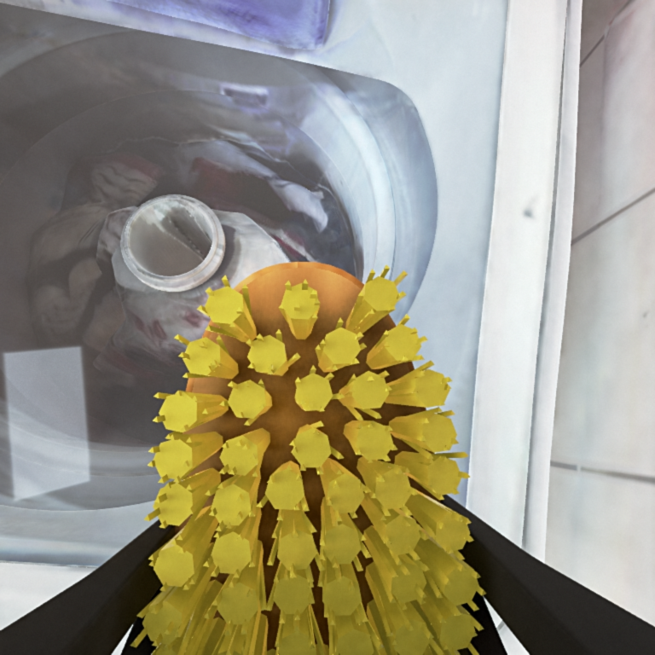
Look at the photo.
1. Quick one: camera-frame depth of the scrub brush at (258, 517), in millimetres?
85
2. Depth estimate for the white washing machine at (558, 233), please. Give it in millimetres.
257
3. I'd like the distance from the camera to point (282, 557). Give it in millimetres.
70
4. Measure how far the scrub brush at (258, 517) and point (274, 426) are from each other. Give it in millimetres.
19
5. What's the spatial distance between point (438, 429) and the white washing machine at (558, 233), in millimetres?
236
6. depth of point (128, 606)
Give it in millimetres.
69
